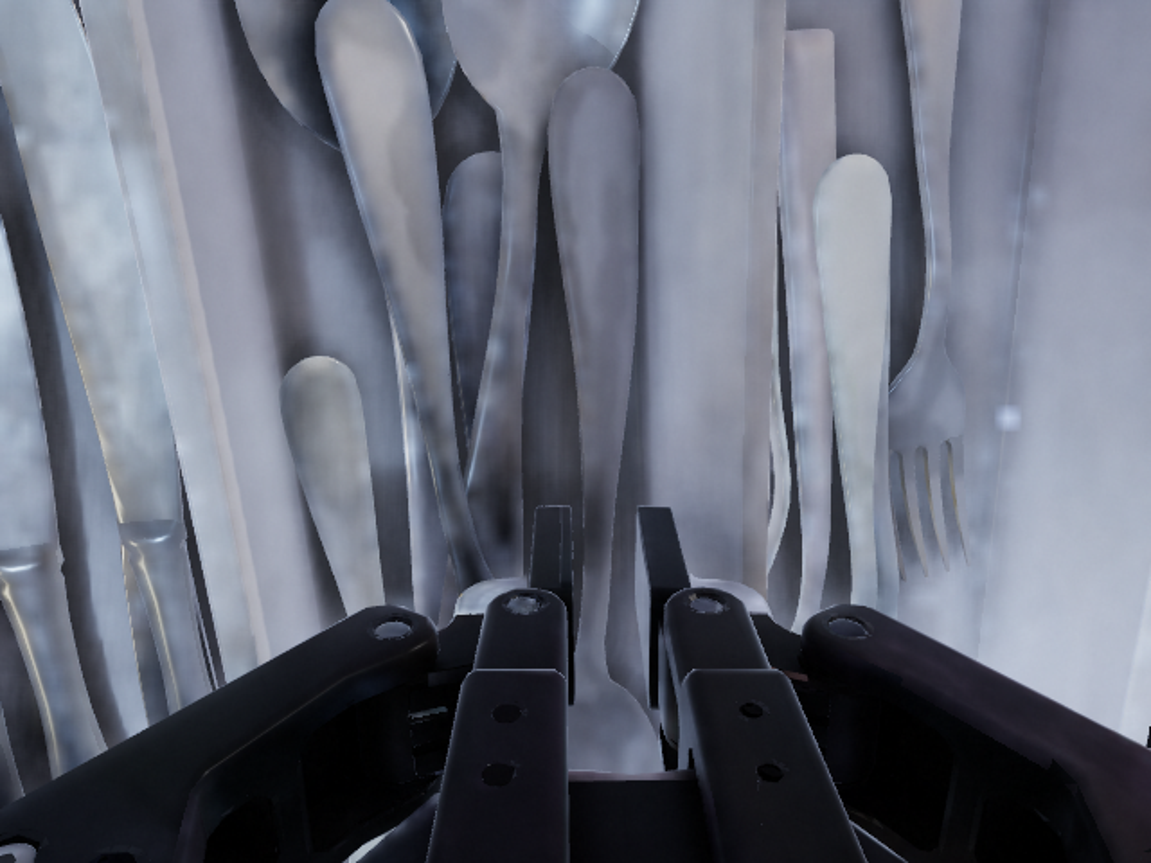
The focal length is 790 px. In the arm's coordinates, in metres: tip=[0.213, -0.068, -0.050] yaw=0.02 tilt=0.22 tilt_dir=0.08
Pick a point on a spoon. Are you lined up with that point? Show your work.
Spoon: at (590, 281)
Where the gripper would land: (591, 531)
Offset right in the picture ≈ -0.001 m
Offset up in the picture ≈ 0.053 m
Picture right, in the arm's axes = (cos(yaw), sin(yaw)) = (cos(0.02), sin(0.02)) = (1.000, 0.020)
Picture up, in the arm's axes = (-sin(yaw), cos(yaw)) = (-0.020, 1.000)
Move = offset right × picture right + offset up × picture up = -0.001 × (1.000, 0.020) + 0.053 × (-0.020, 1.000) = (-0.002, 0.053) m
Target = tip + move = (0.213, -0.068) + (-0.002, 0.053) = (0.211, -0.015) m
Distance to move = √((-0.002)² + 0.053²) = 0.053 m
Lined up (within 0.02 m)? 0.053 ≥ 0.02, so no
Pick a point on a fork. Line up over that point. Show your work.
Fork: at (919, 407)
Where the gripper would land: (591, 531)
Offset right in the picture ≈ 0.083 m
Offset up in the picture ≈ 0.020 m
Picture right, in the arm's axes = (cos(yaw), sin(yaw)) = (cos(0.02), sin(0.02)) = (1.000, 0.020)
Picture up, in the arm's axes = (-sin(yaw), cos(yaw)) = (-0.020, 1.000)
Move = offset right × picture right + offset up × picture up = 0.083 × (1.000, 0.020) + 0.020 × (-0.020, 1.000) = (0.083, 0.022) m
Target = tip + move = (0.213, -0.068) + (0.083, 0.022) = (0.296, -0.046) m
Distance to move = √(0.083² + 0.022²) = 0.086 m
Lined up before the move (within 0.02 m)? 0.086 ≥ 0.02, so no
